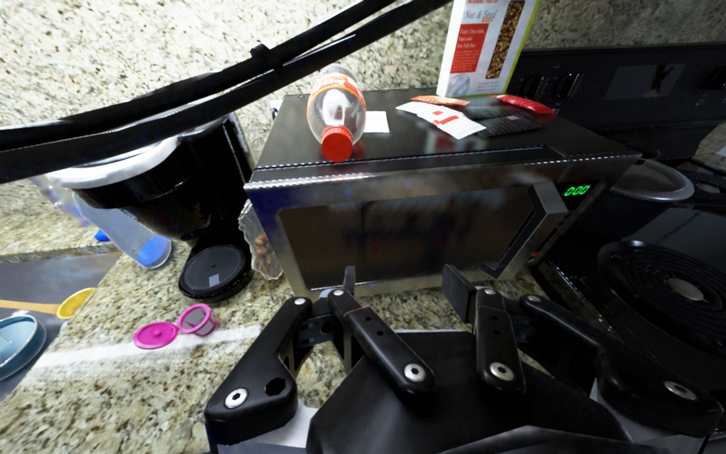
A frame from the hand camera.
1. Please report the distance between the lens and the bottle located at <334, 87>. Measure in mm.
243 millimetres
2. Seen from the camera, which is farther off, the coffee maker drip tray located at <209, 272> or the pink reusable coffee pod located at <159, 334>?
The coffee maker drip tray
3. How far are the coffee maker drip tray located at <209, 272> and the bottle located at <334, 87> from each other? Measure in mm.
431 millimetres
